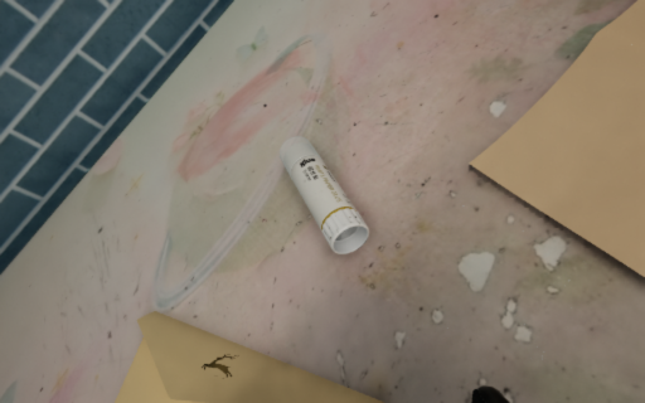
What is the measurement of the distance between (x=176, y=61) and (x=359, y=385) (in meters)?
0.484

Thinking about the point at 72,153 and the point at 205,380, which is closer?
the point at 205,380

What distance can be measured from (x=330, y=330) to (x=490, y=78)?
18.3cm

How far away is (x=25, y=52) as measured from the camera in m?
0.467

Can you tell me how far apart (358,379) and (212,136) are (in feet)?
0.903

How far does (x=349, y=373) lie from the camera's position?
230 mm

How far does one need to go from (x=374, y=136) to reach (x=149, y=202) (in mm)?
248

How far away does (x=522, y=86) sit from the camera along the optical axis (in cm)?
25.1

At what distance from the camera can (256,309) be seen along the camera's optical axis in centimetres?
28.6

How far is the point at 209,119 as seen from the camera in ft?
1.411

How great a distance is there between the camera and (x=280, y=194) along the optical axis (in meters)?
0.323

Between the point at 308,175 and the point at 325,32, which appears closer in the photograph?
the point at 308,175

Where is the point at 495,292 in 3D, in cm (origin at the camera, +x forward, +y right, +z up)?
(20.8, 8.5, -4.5)

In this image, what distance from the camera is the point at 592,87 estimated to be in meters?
0.223

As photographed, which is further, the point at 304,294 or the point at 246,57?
the point at 246,57

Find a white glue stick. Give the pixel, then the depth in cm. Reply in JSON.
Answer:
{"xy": [323, 199], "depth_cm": 26.2}

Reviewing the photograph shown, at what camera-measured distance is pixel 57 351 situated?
1.288 feet

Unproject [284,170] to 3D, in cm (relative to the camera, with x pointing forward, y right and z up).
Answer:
(33.3, -3.0, 2.4)
